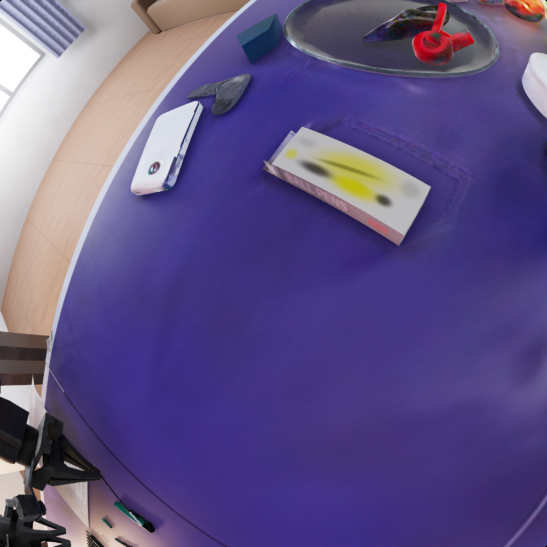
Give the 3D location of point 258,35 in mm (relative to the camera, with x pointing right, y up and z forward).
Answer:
(-24, 376, 300)

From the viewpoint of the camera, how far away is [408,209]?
0.652 feet

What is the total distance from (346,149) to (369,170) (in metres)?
0.032

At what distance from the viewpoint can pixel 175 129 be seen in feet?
1.082

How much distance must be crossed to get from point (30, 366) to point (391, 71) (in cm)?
108.4

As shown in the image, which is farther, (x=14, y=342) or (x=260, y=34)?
(x=14, y=342)

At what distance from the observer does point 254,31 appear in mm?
307

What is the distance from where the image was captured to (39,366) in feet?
1.877

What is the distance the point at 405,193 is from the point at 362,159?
0.051 metres

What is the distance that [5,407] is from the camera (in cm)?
16.5

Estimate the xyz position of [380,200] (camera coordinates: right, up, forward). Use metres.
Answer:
(0.091, 0.062, 0.208)

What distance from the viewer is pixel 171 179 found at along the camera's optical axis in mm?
313

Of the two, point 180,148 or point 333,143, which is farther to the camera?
point 180,148

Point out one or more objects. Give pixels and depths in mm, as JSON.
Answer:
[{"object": "white rounded slab", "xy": [169, 144], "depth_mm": 325}, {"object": "cardboard pen box", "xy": [342, 181], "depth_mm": 222}, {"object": "red pronged ring", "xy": [432, 41], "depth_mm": 219}, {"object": "teal angular block", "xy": [262, 39], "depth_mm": 311}, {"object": "dark grey v-shaped slab", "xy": [221, 104], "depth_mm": 327}]

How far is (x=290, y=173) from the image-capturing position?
0.241 meters

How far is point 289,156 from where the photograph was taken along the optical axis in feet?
0.800

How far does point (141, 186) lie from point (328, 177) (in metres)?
0.256
